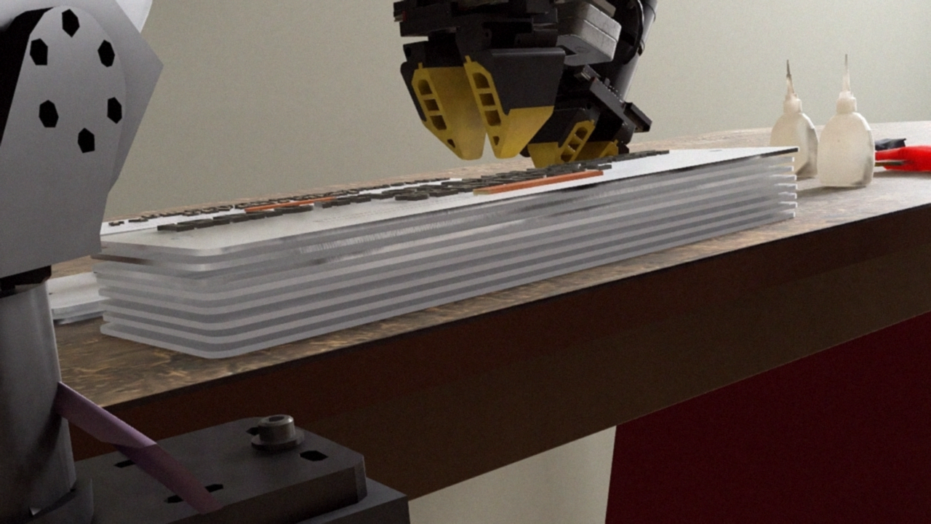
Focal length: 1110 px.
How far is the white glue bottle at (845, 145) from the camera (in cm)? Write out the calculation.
Actual size ≈ 7.5 cm
Edge pixels: (845, 98), (845, 186)
Size in the image = 186 - 98 = 88 px
Distance = focal length · actual size / size in the image = 1110 · 7.5 / 88 = 94.6 cm
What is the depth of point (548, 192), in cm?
61.3
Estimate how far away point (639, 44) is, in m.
0.941
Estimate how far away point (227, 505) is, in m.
0.269
